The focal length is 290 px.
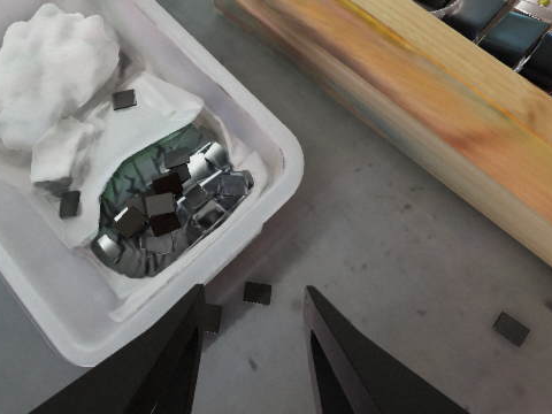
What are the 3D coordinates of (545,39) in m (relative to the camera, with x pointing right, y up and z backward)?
(0.138, 0.087, -0.167)

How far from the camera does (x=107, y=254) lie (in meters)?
0.186

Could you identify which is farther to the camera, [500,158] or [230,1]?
[230,1]

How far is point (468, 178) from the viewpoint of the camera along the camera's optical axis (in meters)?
0.198

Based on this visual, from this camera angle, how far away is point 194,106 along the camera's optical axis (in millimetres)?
184

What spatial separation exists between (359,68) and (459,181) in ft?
0.329

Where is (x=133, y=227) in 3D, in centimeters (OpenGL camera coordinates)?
(-9.6, -1.3, -18.0)

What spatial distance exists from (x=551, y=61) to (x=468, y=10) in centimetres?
4.7

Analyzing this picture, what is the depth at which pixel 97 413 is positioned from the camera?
0.043 metres

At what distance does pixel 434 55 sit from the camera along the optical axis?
0.144 m

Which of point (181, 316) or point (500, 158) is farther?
point (500, 158)

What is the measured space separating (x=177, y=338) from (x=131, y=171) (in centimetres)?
16.0

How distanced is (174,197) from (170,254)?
40mm

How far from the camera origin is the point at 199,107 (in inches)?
7.19

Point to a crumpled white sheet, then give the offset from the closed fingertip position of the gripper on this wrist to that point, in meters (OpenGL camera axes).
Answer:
[41,112], offset (-0.157, 0.101, -0.075)

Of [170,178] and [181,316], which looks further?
[170,178]

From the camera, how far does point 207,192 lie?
195 mm

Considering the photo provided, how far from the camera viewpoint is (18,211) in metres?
0.162
